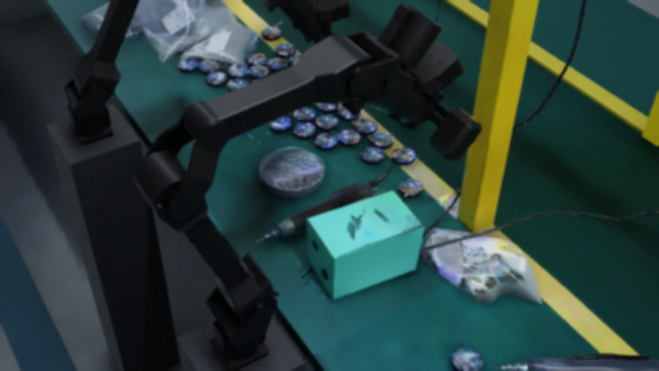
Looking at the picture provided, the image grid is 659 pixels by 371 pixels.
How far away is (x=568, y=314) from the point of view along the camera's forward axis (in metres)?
1.228

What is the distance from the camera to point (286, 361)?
3.800ft

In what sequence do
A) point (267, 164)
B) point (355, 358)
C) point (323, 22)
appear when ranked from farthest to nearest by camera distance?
1. point (323, 22)
2. point (267, 164)
3. point (355, 358)

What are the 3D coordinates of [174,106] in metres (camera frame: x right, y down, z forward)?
(-0.317, -0.162, 1.615)

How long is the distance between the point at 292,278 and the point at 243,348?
0.181 metres

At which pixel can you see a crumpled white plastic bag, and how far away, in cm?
[474,275], 125.7 cm

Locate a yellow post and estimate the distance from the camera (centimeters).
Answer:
[484,161], 124.7 centimeters

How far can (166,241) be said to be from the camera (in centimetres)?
233.8

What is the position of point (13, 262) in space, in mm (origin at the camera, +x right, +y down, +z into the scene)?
(-906, 219, 2265)

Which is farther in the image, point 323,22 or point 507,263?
point 323,22

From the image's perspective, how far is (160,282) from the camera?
1.802m

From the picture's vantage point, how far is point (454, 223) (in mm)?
1376

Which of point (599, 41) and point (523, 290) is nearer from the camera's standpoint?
point (523, 290)

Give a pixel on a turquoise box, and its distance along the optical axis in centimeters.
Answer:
(352,258), 119.3 centimeters

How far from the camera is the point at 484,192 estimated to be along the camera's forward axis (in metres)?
1.296

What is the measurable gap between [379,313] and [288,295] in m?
0.145

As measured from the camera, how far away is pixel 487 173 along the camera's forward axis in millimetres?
1266

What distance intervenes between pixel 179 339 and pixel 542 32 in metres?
1.149

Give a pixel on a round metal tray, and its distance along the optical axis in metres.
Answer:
(285, 157), 1.485 metres

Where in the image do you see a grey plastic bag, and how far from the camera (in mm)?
(240, 47), 1751 mm

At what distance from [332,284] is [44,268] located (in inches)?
51.99

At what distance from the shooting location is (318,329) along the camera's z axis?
120.1 cm
